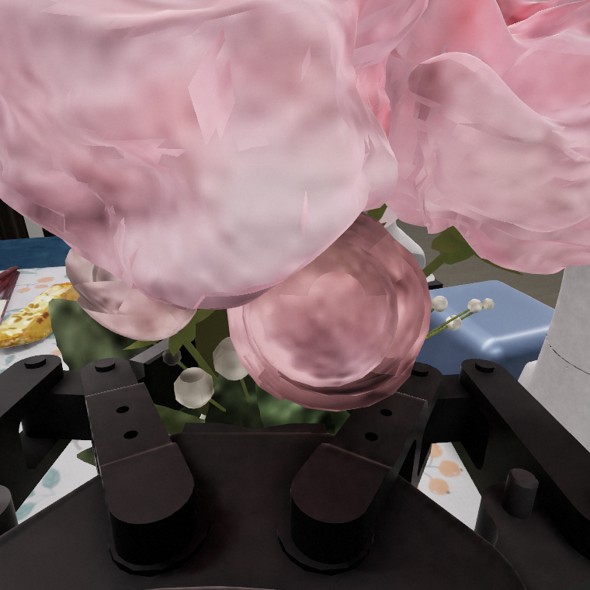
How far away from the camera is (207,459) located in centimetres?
7.9

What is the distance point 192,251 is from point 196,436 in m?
0.059

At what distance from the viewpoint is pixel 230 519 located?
0.066 metres

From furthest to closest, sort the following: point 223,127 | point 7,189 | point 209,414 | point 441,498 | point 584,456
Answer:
point 441,498 → point 209,414 → point 584,456 → point 7,189 → point 223,127

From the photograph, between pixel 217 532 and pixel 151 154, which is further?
pixel 217 532

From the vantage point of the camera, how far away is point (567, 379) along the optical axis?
0.349 meters

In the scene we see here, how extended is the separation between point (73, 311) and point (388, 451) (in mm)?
105

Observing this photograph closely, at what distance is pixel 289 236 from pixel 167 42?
16 millimetres

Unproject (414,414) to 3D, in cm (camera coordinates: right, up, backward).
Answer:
(2.4, -2.5, -8.4)

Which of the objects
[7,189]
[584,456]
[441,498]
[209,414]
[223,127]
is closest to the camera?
[223,127]

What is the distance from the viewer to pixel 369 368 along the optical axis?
0.262ft

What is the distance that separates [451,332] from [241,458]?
624mm

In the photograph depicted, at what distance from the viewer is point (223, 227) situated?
0.035m

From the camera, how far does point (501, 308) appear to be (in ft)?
2.223

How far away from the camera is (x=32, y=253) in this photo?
3.078ft

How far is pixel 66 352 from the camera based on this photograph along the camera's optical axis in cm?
12.7

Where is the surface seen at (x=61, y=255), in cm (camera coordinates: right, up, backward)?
(-52.7, 9.0, -93.4)

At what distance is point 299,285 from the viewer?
7.4 cm

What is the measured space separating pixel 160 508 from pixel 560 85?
74 millimetres

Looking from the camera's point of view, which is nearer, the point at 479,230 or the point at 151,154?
the point at 151,154

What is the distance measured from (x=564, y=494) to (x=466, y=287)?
2.390 feet

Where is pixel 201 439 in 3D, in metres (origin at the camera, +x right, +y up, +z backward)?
(-0.019, -0.030, -0.085)

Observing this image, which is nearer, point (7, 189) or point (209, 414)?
point (7, 189)
